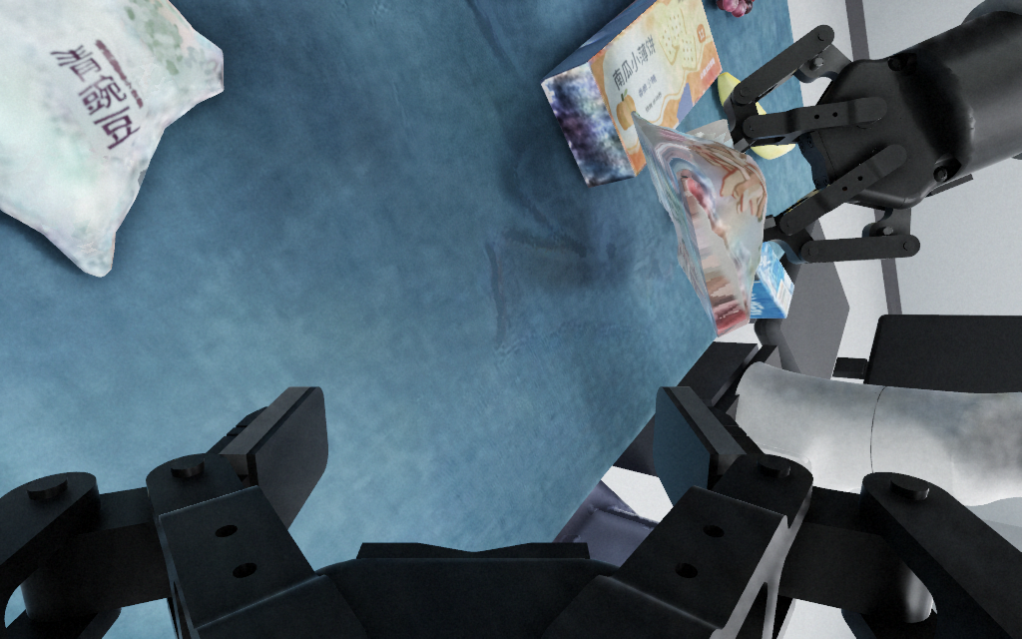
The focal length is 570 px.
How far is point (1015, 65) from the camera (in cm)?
26.9
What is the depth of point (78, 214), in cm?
23.0
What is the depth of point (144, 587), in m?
0.091
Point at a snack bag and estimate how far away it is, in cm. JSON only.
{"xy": [710, 210], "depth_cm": 24.0}
